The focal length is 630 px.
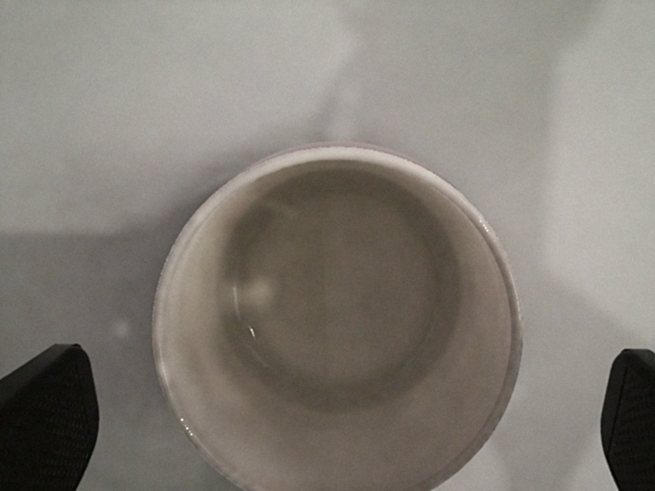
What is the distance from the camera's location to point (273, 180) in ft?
0.658

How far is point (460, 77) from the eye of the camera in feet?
0.713

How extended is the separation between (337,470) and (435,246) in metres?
0.084

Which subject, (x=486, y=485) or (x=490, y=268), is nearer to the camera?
(x=490, y=268)

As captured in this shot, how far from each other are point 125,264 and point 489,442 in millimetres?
144

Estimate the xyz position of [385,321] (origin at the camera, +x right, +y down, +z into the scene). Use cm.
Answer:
(2.0, 2.6, 21.7)

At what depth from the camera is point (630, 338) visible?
220mm

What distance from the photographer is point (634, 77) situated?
0.216 meters

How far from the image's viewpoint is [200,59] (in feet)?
0.719

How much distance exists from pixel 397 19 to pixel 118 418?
0.172 meters

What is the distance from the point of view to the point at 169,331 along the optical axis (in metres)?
0.141

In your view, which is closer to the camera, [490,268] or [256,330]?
[490,268]

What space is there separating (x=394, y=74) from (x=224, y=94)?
0.059 m

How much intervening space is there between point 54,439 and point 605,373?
184 millimetres

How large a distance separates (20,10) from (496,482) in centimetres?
23.6

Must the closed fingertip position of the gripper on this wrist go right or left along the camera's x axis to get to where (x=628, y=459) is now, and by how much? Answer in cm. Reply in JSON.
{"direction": "right", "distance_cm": 5.0}

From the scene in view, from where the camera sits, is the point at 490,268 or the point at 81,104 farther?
the point at 81,104

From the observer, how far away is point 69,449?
115mm

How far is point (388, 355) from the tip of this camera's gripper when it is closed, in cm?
9.5

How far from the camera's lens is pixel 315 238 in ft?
0.708

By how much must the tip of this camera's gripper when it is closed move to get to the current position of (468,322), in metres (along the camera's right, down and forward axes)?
(0.041, -0.003, 0.075)

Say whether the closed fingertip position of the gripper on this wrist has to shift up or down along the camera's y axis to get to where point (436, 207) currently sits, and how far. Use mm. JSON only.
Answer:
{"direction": "up", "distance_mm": 39}

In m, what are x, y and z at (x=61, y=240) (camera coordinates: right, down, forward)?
(-0.094, -0.002, 0.223)

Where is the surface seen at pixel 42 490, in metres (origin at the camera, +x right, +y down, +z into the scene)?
(-0.048, 0.041, 0.106)

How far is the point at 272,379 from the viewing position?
0.705 ft
